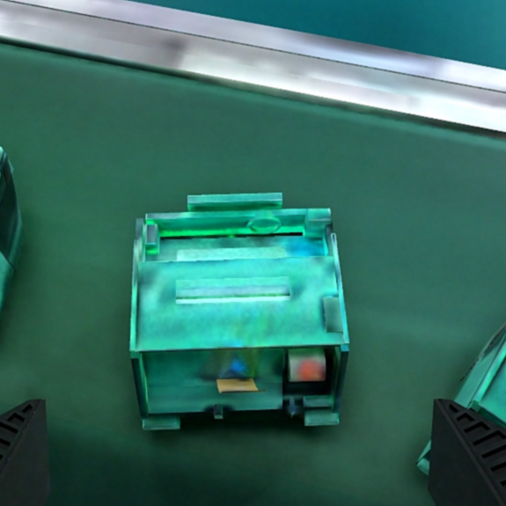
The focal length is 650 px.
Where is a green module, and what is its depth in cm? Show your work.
Location: (219, 298)
Endpoints: (235, 194), (241, 422)
Size in the image = √((241 - 235)² + (422 - 194)²) = 228 px
Actual size ≈ 8.3 cm
Depth = focal length × actual size / size in the image = 650 × 8.3 / 228 = 23.7 cm
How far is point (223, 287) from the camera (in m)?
0.224
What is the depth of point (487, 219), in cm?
28.8
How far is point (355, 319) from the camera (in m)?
0.266
